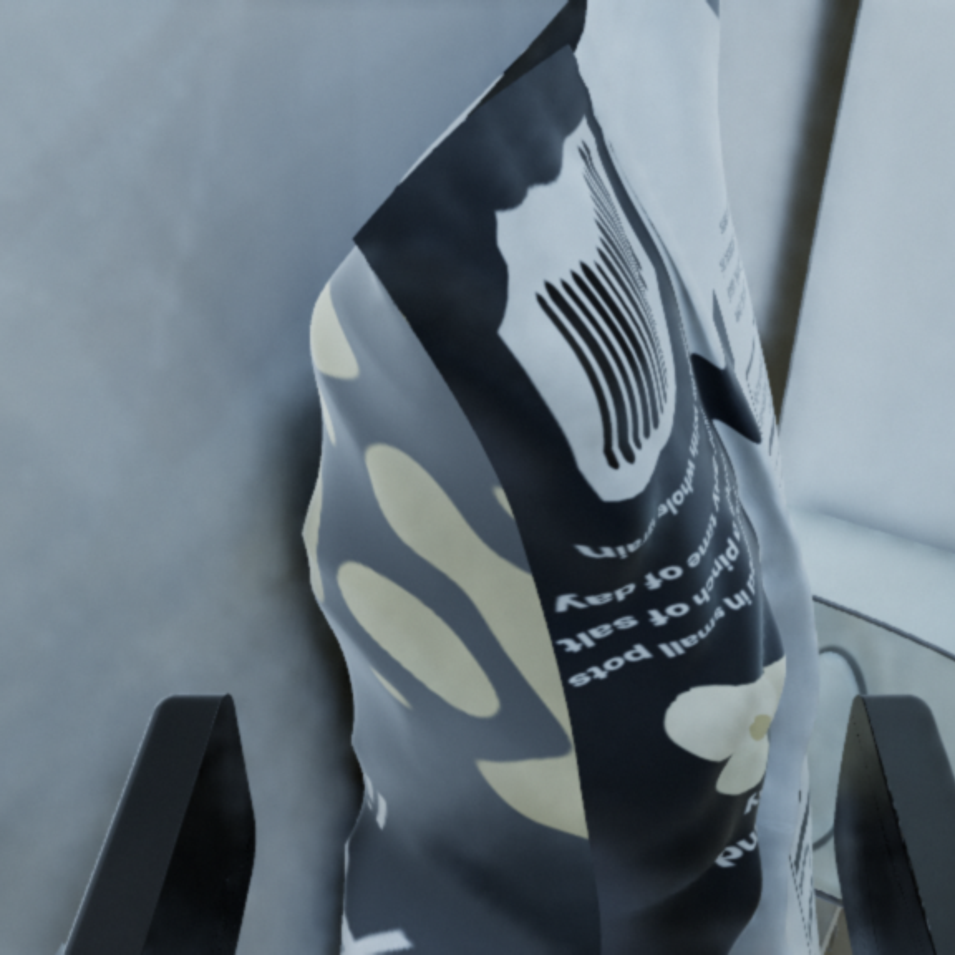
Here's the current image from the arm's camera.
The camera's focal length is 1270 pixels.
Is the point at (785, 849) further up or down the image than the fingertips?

Down

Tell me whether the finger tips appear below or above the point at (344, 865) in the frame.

Above

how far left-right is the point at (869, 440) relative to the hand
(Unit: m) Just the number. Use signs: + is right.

0.076

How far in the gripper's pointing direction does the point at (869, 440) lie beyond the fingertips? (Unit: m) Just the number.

0.173

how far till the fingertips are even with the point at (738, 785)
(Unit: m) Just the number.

0.012

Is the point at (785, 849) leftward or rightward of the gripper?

right

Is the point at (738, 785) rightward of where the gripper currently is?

Yes

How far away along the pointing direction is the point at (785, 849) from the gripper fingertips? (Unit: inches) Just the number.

1.0

